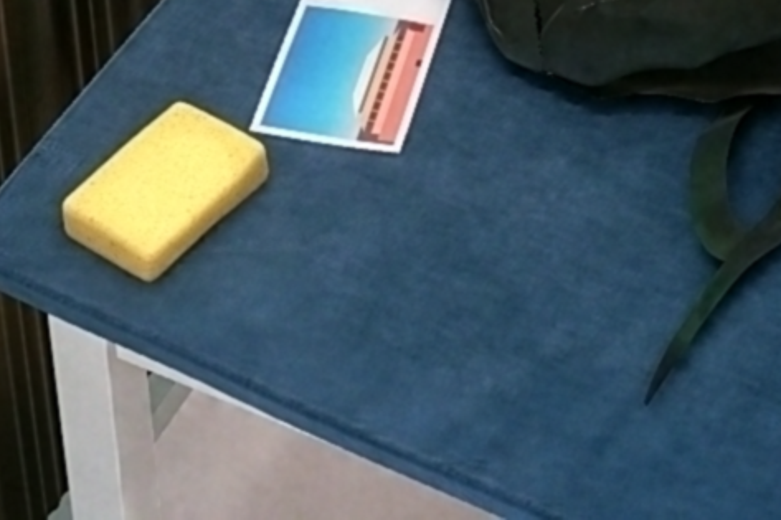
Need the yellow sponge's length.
Approx. 11 centimetres
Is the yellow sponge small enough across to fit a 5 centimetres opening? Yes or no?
No
